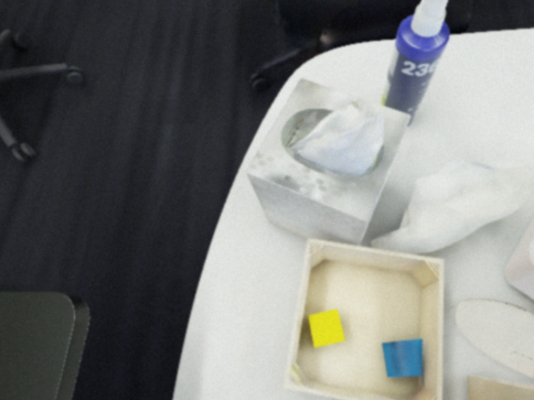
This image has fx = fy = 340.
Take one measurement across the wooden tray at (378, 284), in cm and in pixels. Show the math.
Real size ≈ 13.1 cm
Endpoints: (294, 314), (442, 339)
Size in the image = √((442 - 294)² + (339 - 314)²) = 150 px
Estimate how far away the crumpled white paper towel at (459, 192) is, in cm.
33.5
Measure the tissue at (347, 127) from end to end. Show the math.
Real size ≈ 6.0 cm
Endpoints: (322, 168), (362, 104)
Size in the image = √((362 - 322)² + (168 - 104)²) = 75 px
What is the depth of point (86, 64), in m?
1.532
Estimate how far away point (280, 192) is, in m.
0.296
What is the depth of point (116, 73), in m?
1.504
